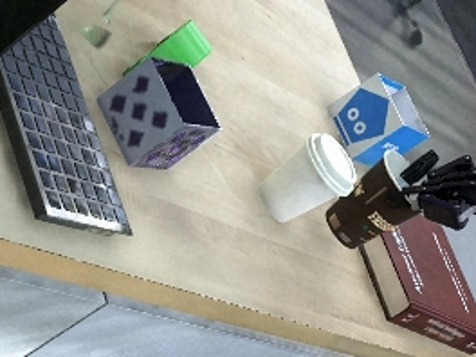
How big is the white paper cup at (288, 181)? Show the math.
Real size ≈ 6.1 cm
Edge pixels: (279, 166), (307, 210)
Size in pixels = √((307 − 279)² + (210 − 166)²) = 52 px
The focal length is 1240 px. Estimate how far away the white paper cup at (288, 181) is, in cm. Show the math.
Depth = focal length × real size / size in pixels = 1240 × 6.1 / 52 = 145.5 cm
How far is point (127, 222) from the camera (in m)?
1.14
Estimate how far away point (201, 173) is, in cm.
136.9
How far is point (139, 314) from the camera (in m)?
1.23
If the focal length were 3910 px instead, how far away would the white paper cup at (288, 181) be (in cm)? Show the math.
Depth = focal length × real size / size in pixels = 3910 × 6.1 / 52 = 458.7 cm
